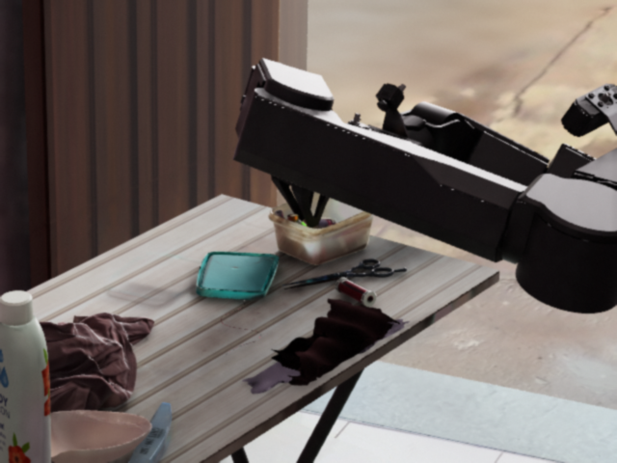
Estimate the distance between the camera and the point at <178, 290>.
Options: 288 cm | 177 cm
288 cm
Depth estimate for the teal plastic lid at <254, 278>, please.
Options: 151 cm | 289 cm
289 cm
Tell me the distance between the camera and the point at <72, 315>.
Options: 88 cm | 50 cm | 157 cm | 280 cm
280 cm
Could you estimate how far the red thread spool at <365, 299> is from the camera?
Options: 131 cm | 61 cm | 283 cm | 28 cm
283 cm
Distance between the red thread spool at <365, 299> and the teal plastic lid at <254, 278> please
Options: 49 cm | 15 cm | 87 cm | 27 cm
15 cm
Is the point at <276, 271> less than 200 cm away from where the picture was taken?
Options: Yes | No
No
